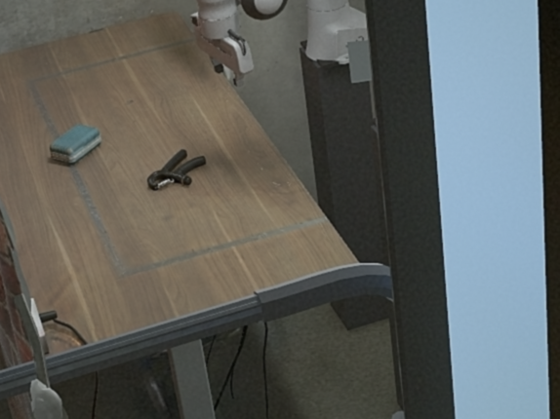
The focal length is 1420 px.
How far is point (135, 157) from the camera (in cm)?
344.7
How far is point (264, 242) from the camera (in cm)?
305.4
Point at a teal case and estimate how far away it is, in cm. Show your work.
Position in the image: (66, 149)
Endpoints: (54, 159), (96, 128)
Size in pixels = √((96 - 54)² + (159 - 128)²) = 52 px
True size ≈ 12.8 cm
Depth = focal length · true size / size in pixels = 1420 · 12.8 / 52 = 349.5 cm
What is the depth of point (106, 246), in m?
3.120
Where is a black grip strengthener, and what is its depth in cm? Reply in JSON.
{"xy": [186, 168], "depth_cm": 333.4}
